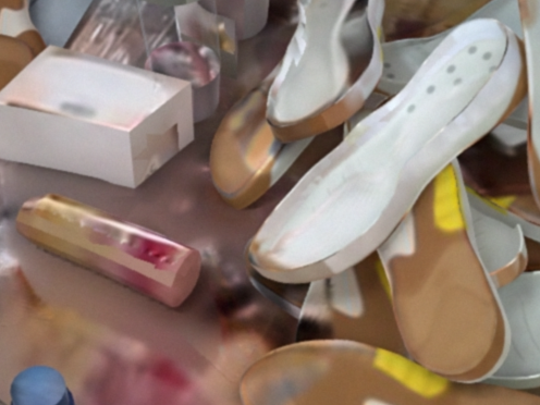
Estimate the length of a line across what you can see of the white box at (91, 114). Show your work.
True size ≈ 10.8 cm
Edge pixels: (79, 173), (104, 58)
Size in the image = √((104 − 79)² + (173 − 58)²) = 118 px
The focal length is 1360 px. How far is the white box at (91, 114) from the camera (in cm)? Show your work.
Depth = focal length × true size / size in the image = 1360 × 10.8 / 118 = 124.5 cm
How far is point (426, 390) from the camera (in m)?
1.052
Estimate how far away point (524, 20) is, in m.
1.033
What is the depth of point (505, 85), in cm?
104.4
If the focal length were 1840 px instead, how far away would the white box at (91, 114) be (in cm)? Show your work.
Depth = focal length × true size / size in the image = 1840 × 10.8 / 118 = 168.4 cm
